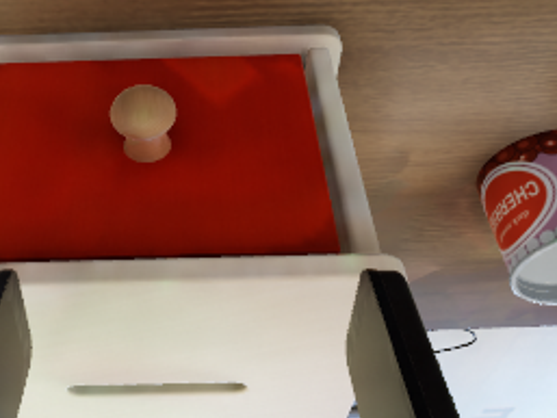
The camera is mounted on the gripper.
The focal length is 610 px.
Question: Let me check the distance from the point at (196,243) to the point at (380,388). Report lengths in centimeters. Digits only.
Answer: 9.1

Question: Who is nearer to the camera, the point at (328,170) or the point at (529,85)?
Answer: point at (328,170)

Question: Need depth of the point at (380,388) from the camera. Report lengths in centimeters. Digits only.
Answer: 9.6

Question: When you look at this photo, can you tell me which of the two, the point at (451,72) or the point at (70,332), is positioned farther away from the camera that took it?
Answer: point at (451,72)

Question: From this vantage point, how far off is the point at (196,243)? Report lengths in centimeters. Digits only.
Answer: 17.7

